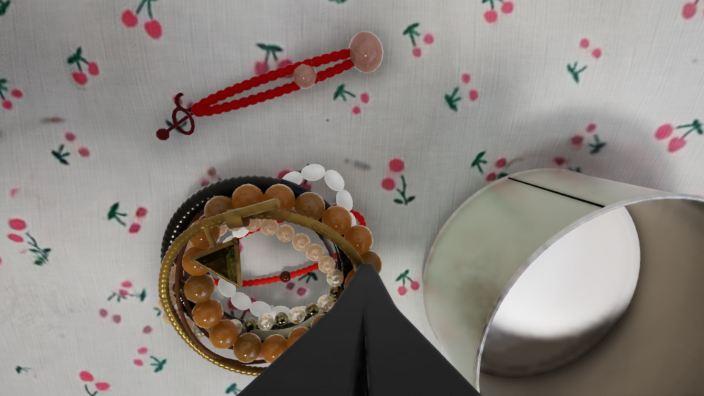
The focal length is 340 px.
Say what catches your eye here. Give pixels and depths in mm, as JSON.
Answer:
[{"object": "thin gold bracelet", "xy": [215, 260], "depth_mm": 111}, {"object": "red string bracelet", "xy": [287, 277], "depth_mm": 149}, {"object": "white oval bead bracelet", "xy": [342, 195], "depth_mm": 135}, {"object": "red cord bracelet", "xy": [360, 58], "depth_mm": 118}]

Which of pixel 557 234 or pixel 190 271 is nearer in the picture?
pixel 557 234

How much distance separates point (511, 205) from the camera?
0.383ft

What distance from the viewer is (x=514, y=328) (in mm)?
154

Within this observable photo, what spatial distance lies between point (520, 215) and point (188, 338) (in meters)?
0.130

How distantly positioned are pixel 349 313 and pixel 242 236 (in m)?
0.076

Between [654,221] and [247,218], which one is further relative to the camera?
[654,221]

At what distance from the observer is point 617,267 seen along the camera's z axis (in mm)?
152

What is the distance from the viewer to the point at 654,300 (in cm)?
14.6

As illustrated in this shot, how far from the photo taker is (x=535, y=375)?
0.524 feet

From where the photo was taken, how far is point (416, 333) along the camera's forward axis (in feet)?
0.222

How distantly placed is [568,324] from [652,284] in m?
0.038

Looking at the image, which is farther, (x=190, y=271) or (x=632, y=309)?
(x=632, y=309)

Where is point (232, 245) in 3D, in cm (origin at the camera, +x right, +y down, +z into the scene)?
(-3.8, 1.5, 11.0)

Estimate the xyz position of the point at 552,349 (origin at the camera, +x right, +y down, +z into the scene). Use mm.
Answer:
(93, 70, 159)

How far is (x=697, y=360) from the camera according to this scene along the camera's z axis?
12.6cm

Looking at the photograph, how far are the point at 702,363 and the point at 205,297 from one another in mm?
183

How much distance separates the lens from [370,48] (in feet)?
0.381
